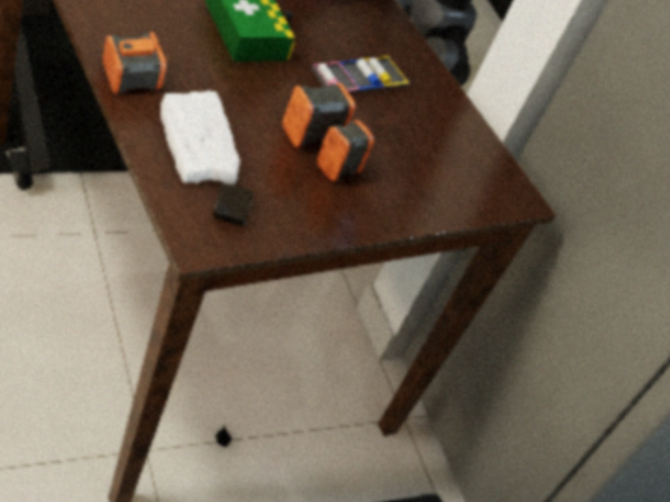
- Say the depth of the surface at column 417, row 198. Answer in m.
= 1.80
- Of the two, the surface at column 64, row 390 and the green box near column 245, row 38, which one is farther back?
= surface at column 64, row 390
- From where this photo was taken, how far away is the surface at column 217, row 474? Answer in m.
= 2.18
